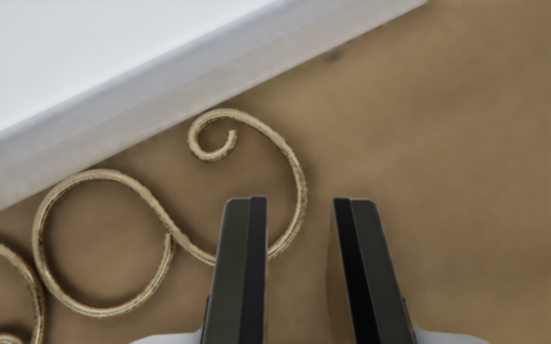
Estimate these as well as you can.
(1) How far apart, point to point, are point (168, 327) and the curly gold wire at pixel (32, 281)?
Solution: ~34 millimeters
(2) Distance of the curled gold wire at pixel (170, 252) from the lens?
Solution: ~114 millimeters
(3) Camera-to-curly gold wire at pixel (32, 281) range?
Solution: ~115 millimeters
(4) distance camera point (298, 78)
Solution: ~117 millimeters
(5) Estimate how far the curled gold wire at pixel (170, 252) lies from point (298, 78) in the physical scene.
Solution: ~52 millimeters
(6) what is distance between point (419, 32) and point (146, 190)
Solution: ~77 millimeters
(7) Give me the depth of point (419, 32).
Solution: ~118 millimeters
